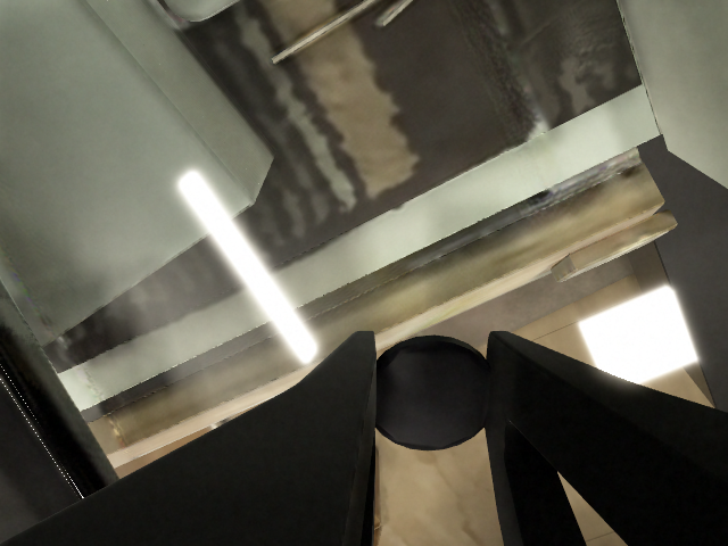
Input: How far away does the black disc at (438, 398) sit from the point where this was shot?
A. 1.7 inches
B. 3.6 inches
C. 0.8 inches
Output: B. 3.6 inches
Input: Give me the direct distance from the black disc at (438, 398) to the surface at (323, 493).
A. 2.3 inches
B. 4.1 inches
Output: A. 2.3 inches
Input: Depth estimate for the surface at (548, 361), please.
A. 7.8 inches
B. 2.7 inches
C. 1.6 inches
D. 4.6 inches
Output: B. 2.7 inches
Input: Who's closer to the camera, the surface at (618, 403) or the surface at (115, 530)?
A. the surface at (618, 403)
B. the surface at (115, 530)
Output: B. the surface at (115, 530)
